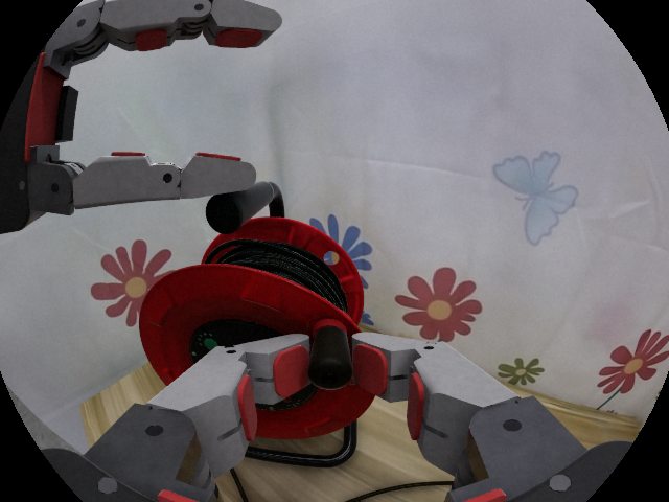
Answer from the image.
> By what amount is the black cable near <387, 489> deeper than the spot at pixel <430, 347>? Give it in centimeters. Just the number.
7.6
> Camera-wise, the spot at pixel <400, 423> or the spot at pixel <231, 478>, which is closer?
spot at pixel <231, 478>
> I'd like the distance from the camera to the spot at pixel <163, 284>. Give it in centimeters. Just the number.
15.8
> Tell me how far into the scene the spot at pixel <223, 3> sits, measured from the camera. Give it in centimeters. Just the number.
8.5
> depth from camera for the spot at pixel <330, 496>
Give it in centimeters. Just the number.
20.1
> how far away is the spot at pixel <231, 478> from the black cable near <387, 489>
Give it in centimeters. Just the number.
20.6
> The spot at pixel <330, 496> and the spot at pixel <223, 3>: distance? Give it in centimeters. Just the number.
48.7
